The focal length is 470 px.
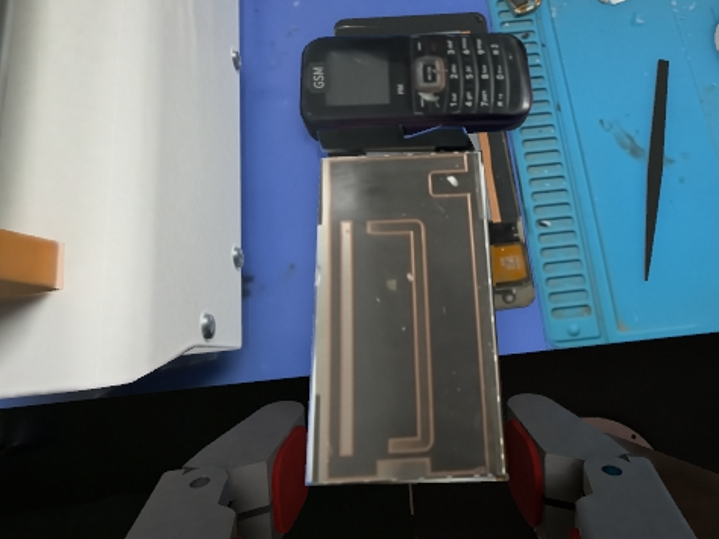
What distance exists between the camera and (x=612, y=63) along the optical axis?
22.6cm

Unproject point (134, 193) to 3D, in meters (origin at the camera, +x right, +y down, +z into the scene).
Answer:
(-0.060, -0.021, 0.133)

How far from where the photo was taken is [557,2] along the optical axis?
0.773ft

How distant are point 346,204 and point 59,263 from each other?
0.116 m

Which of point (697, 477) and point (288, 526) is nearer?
point (288, 526)

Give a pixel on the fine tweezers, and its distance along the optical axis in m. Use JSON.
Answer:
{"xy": [656, 179], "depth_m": 0.210}

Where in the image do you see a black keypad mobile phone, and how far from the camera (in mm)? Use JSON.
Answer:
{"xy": [446, 94], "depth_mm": 213}

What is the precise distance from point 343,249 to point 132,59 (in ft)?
0.343

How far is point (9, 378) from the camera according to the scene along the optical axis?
0.383 feet

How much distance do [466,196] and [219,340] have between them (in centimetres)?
11.9

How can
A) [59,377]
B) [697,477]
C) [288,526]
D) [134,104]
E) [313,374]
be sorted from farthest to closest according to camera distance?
[697,477] → [313,374] → [288,526] → [134,104] → [59,377]

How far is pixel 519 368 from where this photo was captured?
653mm

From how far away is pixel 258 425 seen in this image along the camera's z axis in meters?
0.190

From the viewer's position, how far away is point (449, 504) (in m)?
0.633

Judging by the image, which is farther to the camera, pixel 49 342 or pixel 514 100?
pixel 514 100

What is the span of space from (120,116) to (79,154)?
15 millimetres

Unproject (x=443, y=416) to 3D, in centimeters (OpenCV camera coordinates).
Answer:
(3.5, 5.9, 19.2)

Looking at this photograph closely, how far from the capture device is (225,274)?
0.193 metres

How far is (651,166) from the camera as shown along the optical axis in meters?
0.211
